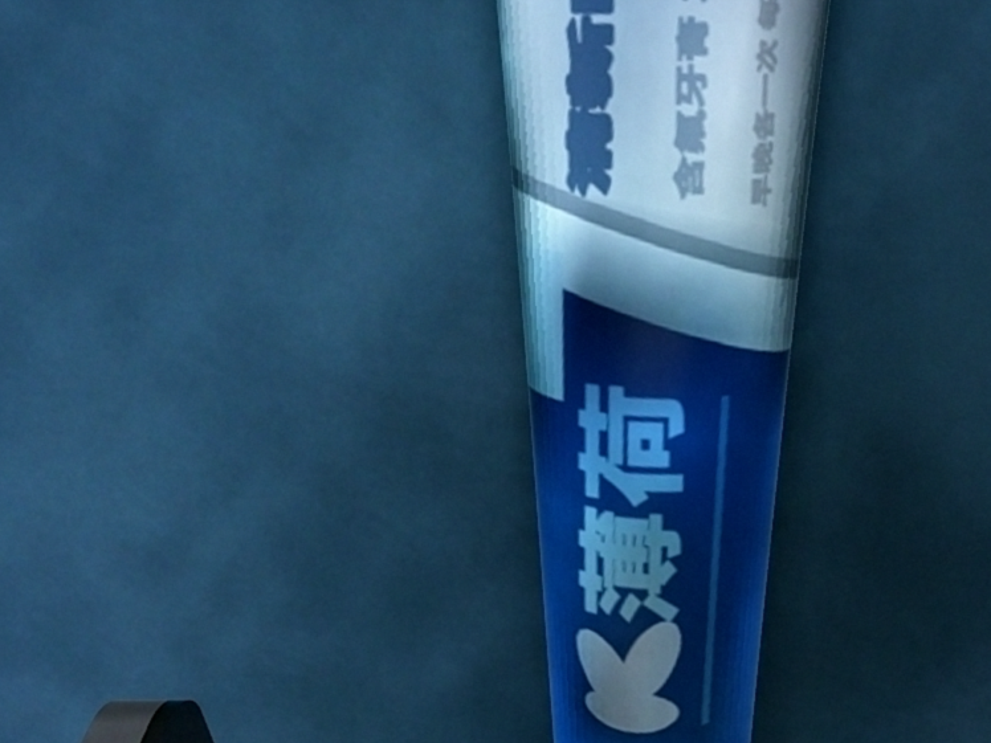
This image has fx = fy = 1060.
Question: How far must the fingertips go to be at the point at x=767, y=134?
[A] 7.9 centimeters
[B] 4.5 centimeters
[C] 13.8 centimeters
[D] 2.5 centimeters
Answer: [A] 7.9 centimeters

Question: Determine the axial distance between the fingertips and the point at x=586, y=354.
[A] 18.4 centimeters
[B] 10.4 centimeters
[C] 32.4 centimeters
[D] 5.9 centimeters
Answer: [D] 5.9 centimeters

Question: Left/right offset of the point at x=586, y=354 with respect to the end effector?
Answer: Left: 1.0 centimeters

